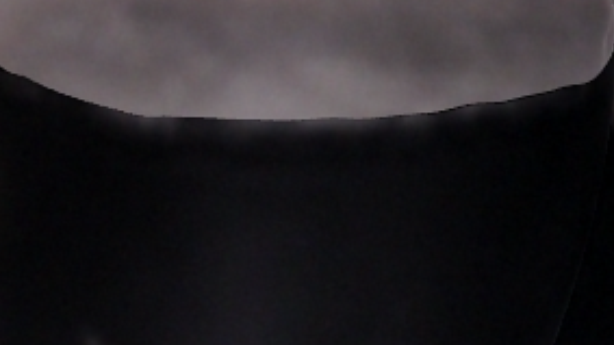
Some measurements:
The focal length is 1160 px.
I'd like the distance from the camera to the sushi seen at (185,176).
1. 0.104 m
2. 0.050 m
2
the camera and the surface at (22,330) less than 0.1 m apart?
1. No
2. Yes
2
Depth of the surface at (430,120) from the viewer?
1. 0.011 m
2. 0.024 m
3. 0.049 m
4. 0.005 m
3
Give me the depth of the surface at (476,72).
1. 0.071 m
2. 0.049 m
2
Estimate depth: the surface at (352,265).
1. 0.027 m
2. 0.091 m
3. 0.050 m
3
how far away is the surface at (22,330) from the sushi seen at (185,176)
0.014 m
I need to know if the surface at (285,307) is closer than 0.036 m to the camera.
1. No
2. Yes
1
